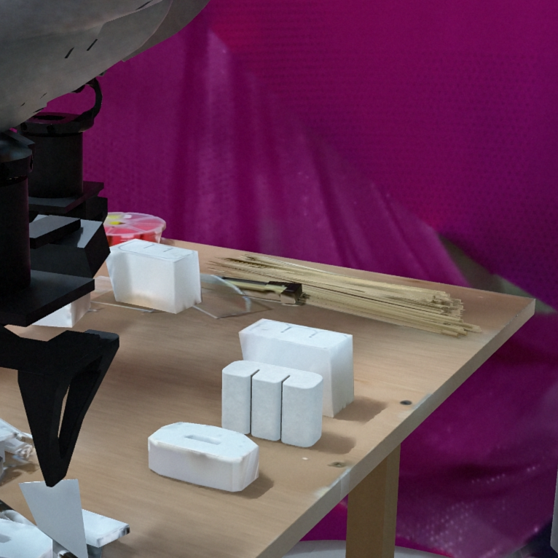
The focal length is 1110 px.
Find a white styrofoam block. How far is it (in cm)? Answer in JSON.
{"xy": [245, 387], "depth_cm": 77.0}
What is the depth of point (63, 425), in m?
0.57
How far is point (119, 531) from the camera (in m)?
0.62
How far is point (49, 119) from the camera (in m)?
0.98
